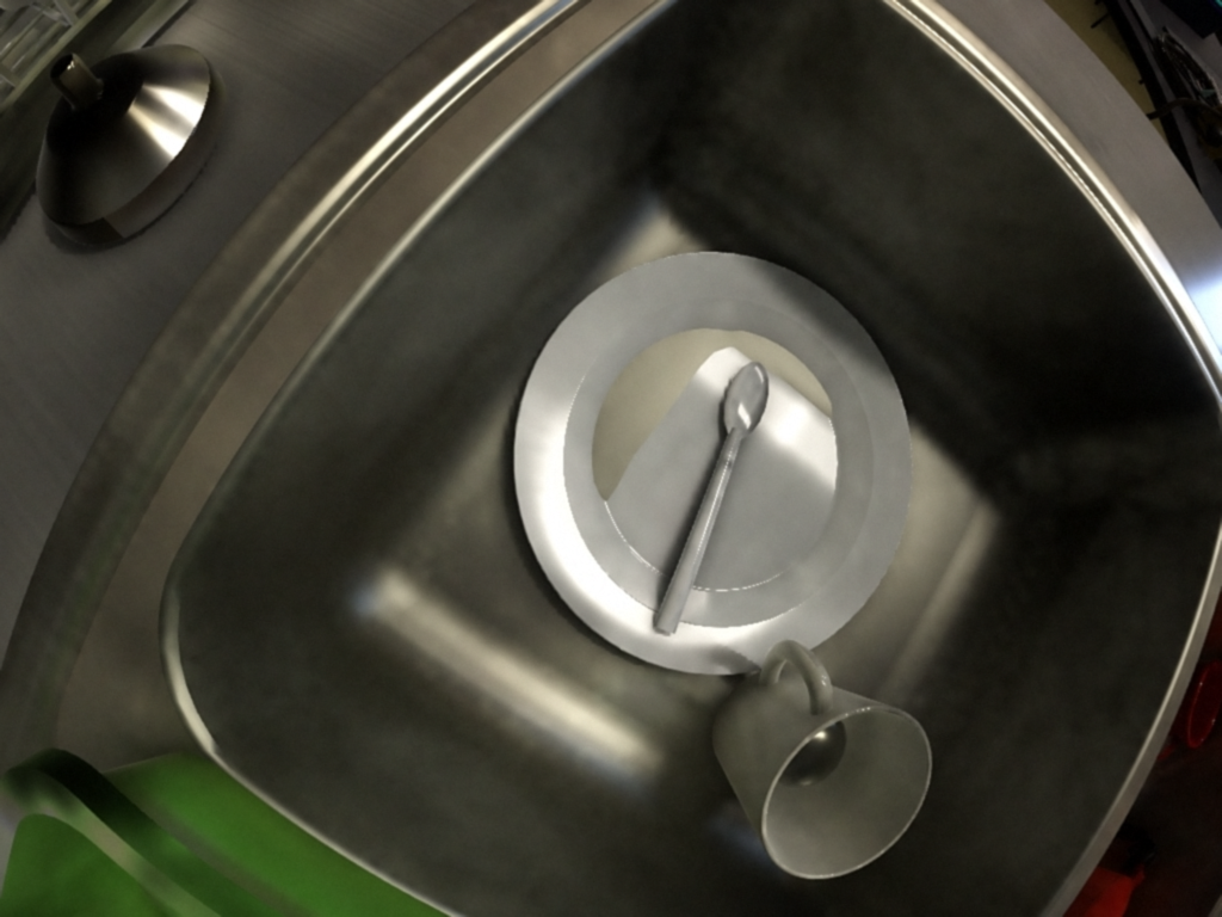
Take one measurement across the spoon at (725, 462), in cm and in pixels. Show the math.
Actual size ≈ 16.4 cm
Opposite edges: (672, 632), (758, 361)
Apparent size = √((758 − 672)² + (632 − 361)²) = 284 px
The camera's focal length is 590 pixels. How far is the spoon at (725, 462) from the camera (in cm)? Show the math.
Depth = focal length × actual size / apparent size = 590 × 16.4 / 284 = 34.1 cm
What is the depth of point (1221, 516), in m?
0.20
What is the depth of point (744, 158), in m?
0.32
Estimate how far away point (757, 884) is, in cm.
27.8
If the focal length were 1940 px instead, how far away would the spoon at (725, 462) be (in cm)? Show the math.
Depth = focal length × actual size / apparent size = 1940 × 16.4 / 284 = 112.0 cm
